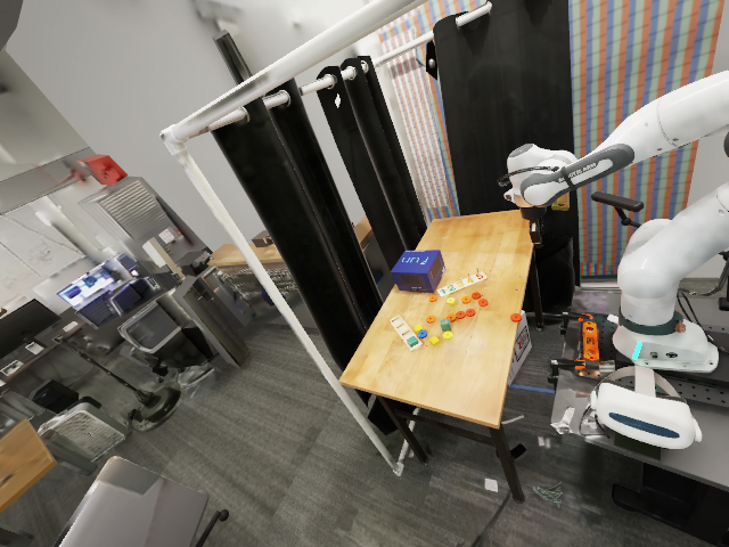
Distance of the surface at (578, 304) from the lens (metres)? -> 1.20
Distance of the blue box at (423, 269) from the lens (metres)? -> 1.35
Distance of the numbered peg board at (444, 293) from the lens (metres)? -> 1.34
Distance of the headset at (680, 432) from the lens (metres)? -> 0.65
